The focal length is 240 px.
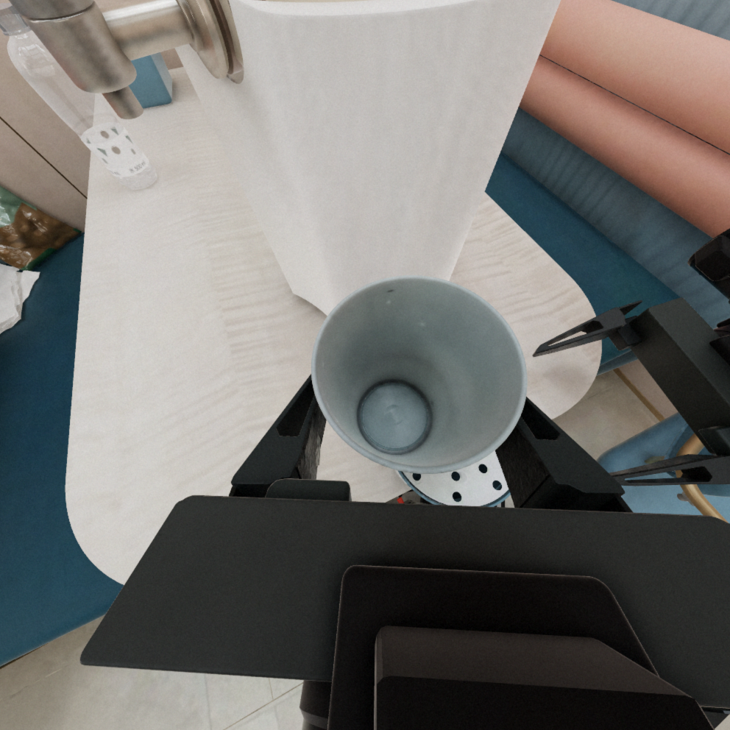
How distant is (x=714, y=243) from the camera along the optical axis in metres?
0.18

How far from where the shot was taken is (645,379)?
92.7 cm

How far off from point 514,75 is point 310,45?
0.09m

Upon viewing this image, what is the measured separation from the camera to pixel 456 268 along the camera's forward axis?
13.20 inches

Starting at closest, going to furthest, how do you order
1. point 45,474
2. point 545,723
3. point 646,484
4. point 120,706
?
point 545,723, point 646,484, point 45,474, point 120,706

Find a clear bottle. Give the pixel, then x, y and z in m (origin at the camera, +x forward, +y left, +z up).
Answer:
[119, 156], at (0.388, 0.397, 0.339)

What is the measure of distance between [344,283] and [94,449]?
0.32 m

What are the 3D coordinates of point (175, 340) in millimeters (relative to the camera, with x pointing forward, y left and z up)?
(308, 243, 32)

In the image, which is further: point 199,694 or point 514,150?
point 514,150

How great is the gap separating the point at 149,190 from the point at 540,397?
2.313ft

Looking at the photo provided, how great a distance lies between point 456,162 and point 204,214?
0.45 meters

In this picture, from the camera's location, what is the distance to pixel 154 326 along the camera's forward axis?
0.32 metres

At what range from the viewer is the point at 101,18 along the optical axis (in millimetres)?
89

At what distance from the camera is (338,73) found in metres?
0.09

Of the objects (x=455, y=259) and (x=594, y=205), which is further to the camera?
(x=594, y=205)

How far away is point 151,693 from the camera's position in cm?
70.9

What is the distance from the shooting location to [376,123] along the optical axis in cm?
10.2

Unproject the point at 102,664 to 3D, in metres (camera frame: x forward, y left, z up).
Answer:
(0.035, 0.037, -0.043)

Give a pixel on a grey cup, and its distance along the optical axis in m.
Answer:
(408, 387), 0.190 m
